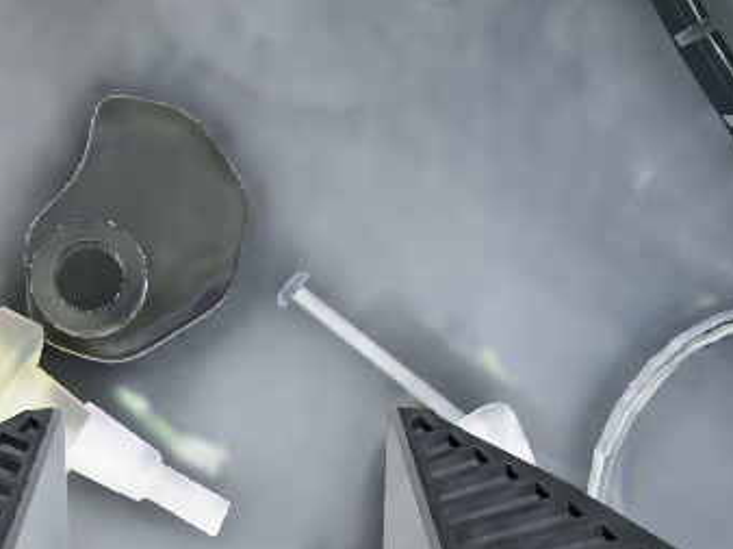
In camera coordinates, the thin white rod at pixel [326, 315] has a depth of 8.5 inches.
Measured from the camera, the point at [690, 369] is 9.0 inches away.
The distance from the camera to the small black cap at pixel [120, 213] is 8.2 inches.
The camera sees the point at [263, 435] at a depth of 8.5 inches.
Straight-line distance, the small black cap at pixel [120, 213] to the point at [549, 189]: 3.0 inches.
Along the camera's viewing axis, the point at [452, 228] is 8.9 inches out.
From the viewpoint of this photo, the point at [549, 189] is 9.0 inches away.
